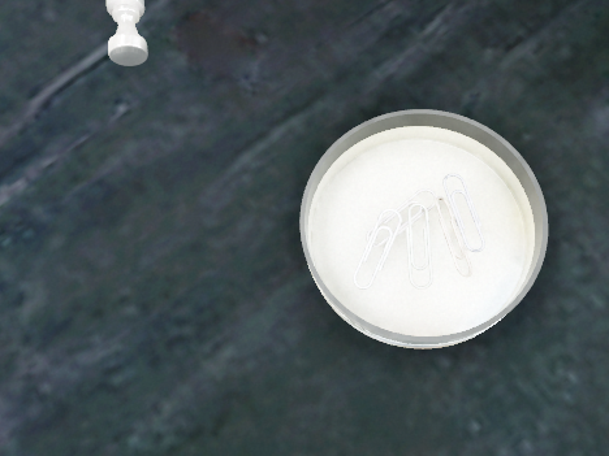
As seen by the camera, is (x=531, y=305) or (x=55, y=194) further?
(x=55, y=194)

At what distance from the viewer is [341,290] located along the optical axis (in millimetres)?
188

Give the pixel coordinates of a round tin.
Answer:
(502, 277)

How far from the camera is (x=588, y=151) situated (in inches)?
7.58

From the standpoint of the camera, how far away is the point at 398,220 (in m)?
0.186

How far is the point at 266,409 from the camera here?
0.594 ft

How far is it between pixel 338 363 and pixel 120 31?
120mm

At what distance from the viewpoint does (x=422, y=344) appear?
6.71 inches

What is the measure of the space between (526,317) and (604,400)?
0.031m

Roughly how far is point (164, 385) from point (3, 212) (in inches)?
3.57

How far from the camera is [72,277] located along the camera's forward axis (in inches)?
7.94

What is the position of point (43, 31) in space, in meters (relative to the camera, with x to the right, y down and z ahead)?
(-0.108, -0.081, 0.235)

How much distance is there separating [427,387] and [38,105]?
0.178 metres

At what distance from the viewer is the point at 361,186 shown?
19.7 centimetres

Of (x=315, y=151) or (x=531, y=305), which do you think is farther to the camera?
(x=315, y=151)

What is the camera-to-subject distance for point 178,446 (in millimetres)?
181

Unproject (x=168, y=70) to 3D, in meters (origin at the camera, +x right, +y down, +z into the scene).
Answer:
(-0.053, -0.061, 0.222)

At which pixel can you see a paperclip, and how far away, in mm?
(449,240), 181 mm
